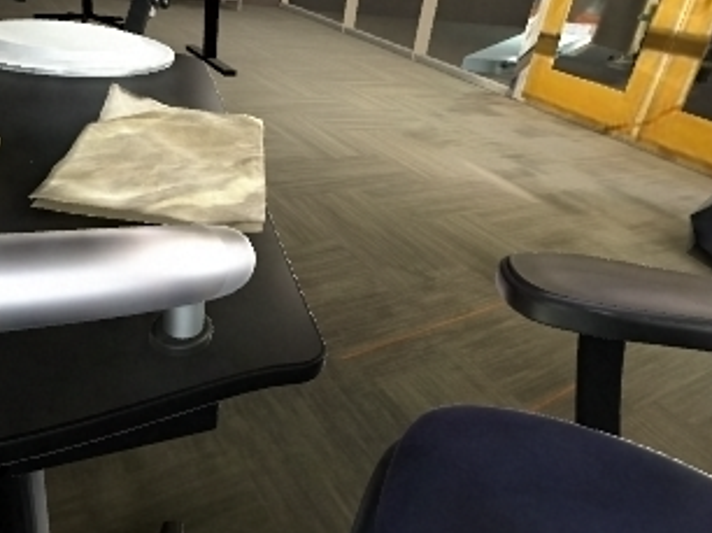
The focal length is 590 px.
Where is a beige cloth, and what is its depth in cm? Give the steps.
Location: (131, 140)
Endpoints: (72, 146), (265, 170)
Span in the image = sqrt((265 - 72)^2 + (170 - 146)^2) = 194 px
Actual span ≈ 10.9 cm
Depth = focal length * actual span / span in the image = 590 * 10.9 / 194 = 33.1 cm
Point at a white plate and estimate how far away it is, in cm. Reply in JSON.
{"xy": [82, 47], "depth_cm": 50.6}
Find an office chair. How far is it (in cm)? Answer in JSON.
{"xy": [522, 508], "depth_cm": 42.1}
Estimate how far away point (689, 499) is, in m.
0.452
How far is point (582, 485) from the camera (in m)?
0.447
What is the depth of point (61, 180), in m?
0.292
